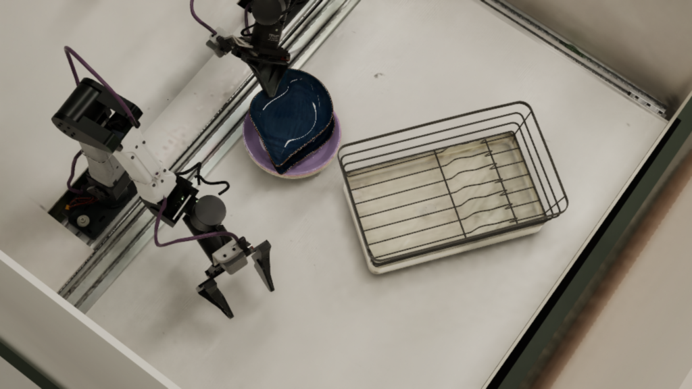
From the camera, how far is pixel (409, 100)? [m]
Around 2.36m.
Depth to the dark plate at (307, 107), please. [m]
Depth: 2.23m.
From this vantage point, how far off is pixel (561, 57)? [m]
I'd say 2.42m.
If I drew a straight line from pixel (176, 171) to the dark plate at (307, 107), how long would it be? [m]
Roughly 0.31m in a straight line.
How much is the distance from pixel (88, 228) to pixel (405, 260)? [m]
The distance is about 0.63m.
